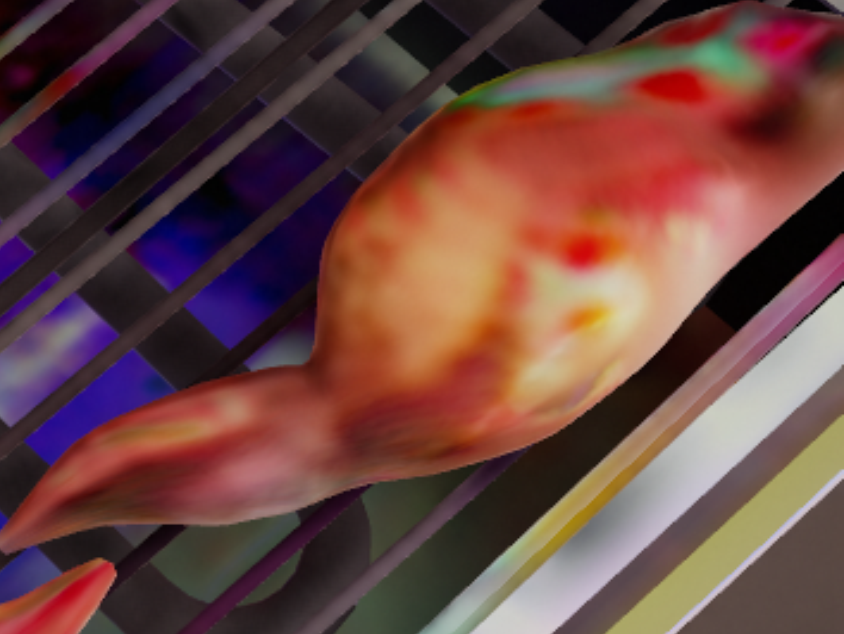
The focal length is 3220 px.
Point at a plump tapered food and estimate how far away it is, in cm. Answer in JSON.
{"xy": [678, 151], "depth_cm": 52.8}
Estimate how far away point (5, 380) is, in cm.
77.4
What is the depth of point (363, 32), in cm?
59.5
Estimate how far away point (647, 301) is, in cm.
52.4
